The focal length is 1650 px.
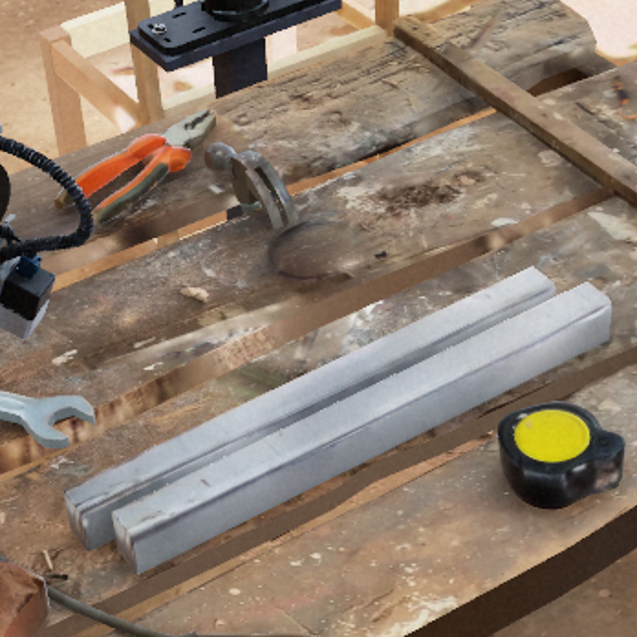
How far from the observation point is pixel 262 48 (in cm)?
173.9

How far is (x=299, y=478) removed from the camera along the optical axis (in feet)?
3.870

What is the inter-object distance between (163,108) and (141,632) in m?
1.495

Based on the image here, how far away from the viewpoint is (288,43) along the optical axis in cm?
295.4

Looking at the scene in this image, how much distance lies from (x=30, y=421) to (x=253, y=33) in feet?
1.967

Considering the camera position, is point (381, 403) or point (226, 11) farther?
point (226, 11)

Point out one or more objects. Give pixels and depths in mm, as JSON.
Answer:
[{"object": "silver-grey bars", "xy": [410, 396], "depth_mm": 1210}, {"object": "tape measure", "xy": [575, 449], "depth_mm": 1157}]

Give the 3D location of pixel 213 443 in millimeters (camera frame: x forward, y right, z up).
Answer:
(1176, -75, -89)

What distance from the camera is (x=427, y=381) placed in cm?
122.1

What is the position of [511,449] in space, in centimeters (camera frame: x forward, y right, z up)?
(116.1, 13.5, -9.2)

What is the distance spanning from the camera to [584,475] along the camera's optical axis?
1.158m

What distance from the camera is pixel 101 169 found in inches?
59.18

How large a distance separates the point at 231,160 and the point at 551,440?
45.3 centimetres

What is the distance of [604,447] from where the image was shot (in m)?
1.159

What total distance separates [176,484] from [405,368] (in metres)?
0.210

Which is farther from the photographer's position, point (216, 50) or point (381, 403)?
point (216, 50)

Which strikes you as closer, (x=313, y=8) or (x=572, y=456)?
(x=572, y=456)

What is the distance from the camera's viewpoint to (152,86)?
241.7 centimetres
